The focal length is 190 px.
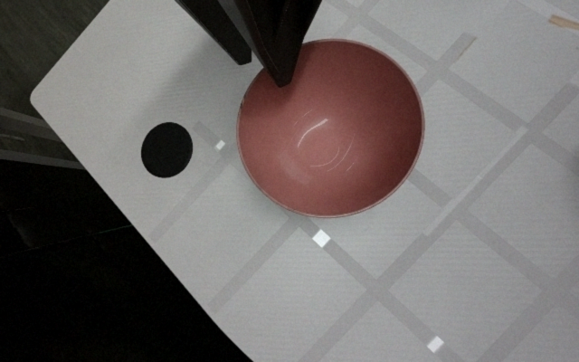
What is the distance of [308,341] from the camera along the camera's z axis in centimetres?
16.1

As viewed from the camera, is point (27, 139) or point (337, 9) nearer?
point (337, 9)

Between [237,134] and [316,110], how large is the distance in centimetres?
8.1

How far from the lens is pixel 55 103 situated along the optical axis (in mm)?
224

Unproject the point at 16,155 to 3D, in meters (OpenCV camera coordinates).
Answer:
(-0.681, -0.064, 0.464)

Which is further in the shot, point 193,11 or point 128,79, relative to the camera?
point 128,79

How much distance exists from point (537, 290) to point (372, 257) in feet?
0.399

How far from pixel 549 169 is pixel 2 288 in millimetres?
675

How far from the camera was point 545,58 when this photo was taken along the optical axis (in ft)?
0.513

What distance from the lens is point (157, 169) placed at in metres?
0.194

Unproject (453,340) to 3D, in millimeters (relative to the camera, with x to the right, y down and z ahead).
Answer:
(130, 126, 147)

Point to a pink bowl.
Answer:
[365, 104]

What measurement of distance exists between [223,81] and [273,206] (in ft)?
0.465

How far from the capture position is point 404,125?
124 millimetres

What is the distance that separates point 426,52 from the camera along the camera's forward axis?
0.170 m

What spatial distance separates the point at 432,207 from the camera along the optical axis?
158 millimetres

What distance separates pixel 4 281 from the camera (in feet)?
0.935

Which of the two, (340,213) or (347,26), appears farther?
(347,26)
